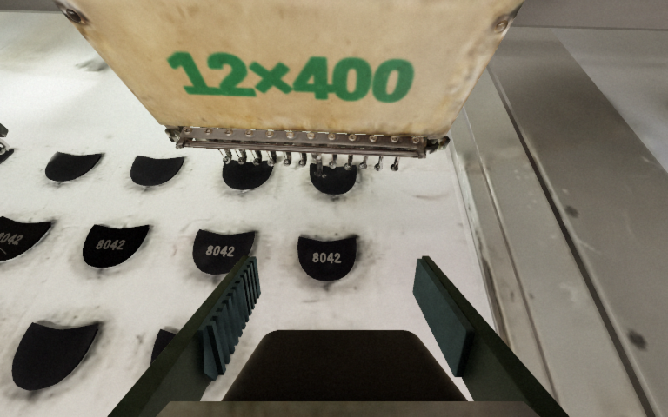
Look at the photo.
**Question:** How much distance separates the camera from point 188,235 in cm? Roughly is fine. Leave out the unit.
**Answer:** 21

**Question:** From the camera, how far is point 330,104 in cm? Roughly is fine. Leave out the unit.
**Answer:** 14

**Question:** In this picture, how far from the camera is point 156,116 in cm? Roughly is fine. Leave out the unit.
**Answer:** 15

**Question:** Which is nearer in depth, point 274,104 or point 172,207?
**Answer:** point 274,104

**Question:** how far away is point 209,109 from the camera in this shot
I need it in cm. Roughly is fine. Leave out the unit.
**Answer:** 14

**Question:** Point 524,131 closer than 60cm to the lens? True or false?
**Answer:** true

